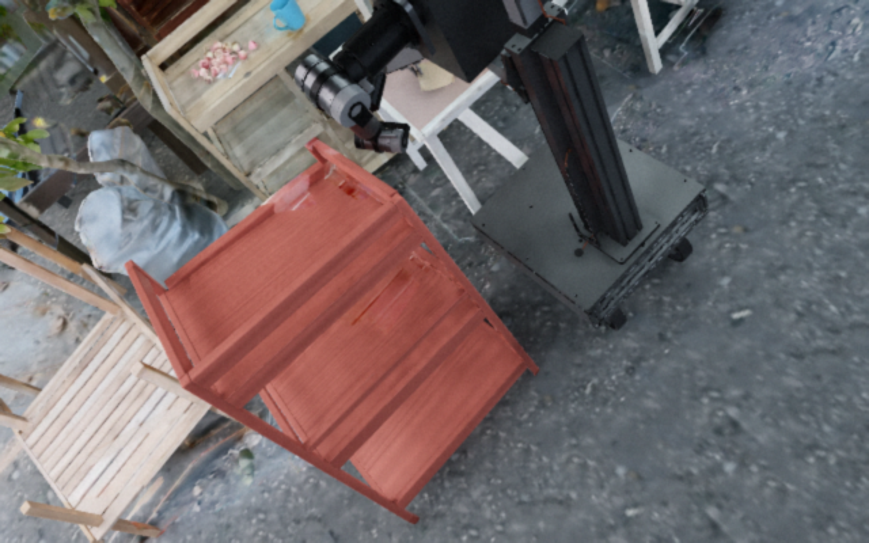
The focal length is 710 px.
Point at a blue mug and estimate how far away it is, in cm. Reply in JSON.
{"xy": [288, 11], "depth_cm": 243.8}
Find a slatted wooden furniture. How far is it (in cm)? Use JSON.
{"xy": [116, 409], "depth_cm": 271.4}
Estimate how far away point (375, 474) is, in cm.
228.5
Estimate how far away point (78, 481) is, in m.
2.609
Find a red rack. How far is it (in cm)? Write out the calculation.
Position in the image: (283, 326)
Opposite edges: (236, 420), (446, 254)
Size in pixels = √((446 − 236)² + (420 − 254)²) = 268 px
True size ≈ 64.2 cm
Distance = focal length × true size / size in pixels = 710 × 64.2 / 268 = 170.1 cm
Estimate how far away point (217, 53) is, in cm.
258.4
